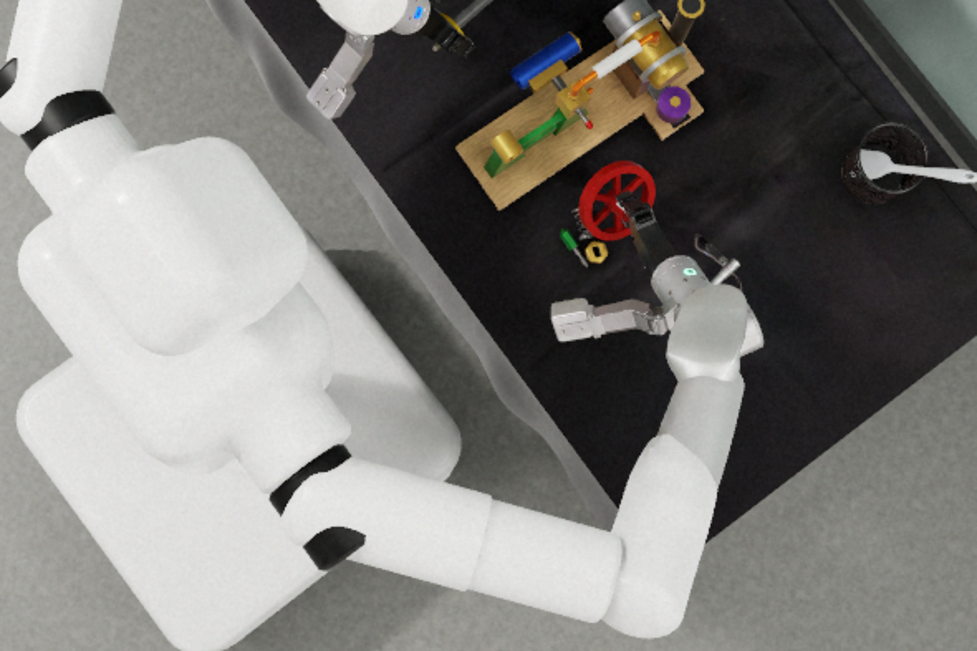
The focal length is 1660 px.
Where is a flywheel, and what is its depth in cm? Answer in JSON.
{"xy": [615, 207], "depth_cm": 196.2}
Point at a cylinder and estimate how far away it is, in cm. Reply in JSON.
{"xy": [550, 68], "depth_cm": 196.4}
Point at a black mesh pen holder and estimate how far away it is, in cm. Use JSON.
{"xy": [896, 179], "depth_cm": 206.4}
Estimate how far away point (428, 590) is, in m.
2.693
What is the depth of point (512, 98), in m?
2.067
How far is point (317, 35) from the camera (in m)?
2.068
